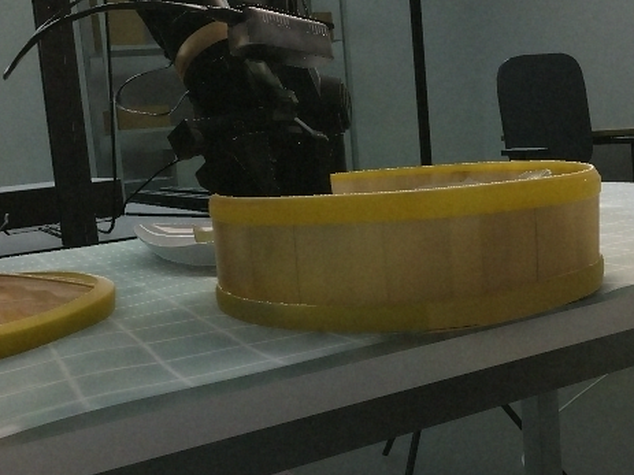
Operator: Estimate depth: the spot at (x=325, y=58).
Robot: 52.0 cm
Operator: Estimate depth: the plate at (x=182, y=249).
Robot: 67.2 cm
Operator: Estimate depth: the bamboo steamer basket at (x=538, y=260).
Robot: 44.3 cm
